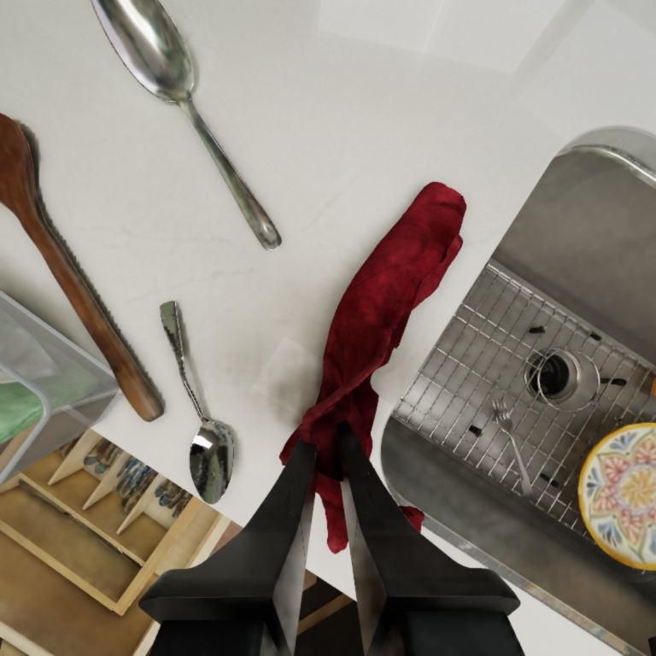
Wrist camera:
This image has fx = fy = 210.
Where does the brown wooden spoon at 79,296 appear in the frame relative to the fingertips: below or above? Above.
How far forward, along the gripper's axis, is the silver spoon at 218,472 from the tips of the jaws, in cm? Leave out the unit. 2.4
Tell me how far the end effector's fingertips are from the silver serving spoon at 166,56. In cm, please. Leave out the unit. 33.2
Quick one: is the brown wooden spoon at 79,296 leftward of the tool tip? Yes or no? Yes.
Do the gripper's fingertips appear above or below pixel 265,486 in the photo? Above.
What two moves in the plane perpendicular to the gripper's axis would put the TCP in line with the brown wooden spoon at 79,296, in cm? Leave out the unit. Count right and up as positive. -21.2, 4.3
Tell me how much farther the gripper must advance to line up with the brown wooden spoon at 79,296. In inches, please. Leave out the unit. 3.6
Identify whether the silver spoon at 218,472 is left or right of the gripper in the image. left
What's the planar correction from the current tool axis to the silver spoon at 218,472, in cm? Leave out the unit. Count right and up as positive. -9.2, -9.1
